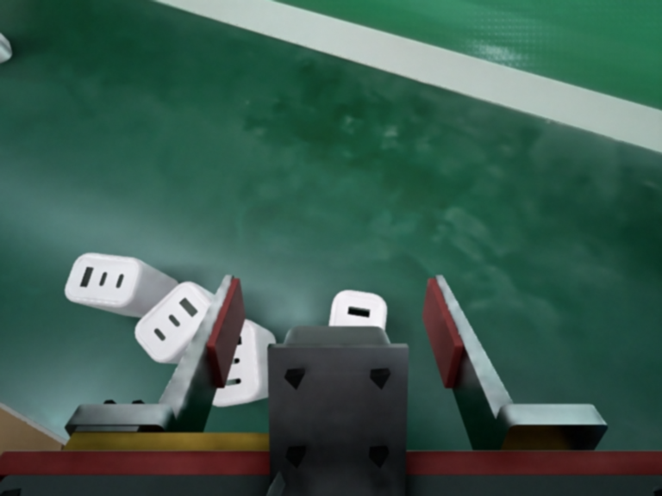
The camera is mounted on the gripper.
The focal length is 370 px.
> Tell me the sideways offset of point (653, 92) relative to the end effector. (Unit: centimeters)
right 26.2
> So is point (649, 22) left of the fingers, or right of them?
right
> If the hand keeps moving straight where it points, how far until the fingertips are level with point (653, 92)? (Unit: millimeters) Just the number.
187
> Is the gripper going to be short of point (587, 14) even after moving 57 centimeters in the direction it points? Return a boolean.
false
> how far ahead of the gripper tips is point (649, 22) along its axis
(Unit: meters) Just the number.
0.244
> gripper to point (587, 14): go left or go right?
right
